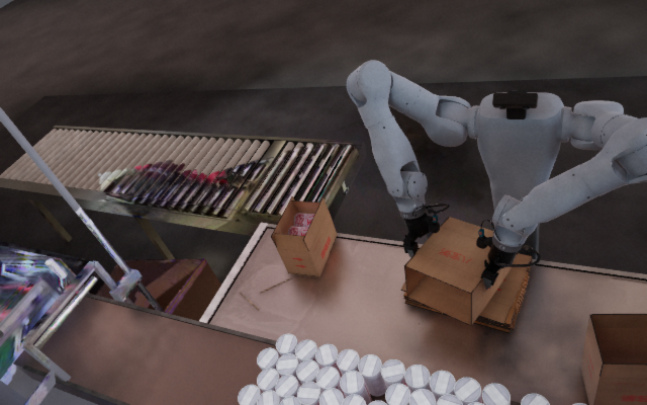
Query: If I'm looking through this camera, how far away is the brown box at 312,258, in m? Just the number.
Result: 1.78
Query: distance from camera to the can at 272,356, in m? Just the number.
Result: 1.49
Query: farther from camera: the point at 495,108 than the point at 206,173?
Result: No.
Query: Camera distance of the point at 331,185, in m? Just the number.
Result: 2.42
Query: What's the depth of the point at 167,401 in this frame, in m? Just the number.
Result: 1.61
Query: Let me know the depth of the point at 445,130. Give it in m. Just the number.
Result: 1.48
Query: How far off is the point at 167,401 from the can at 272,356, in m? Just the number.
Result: 0.41
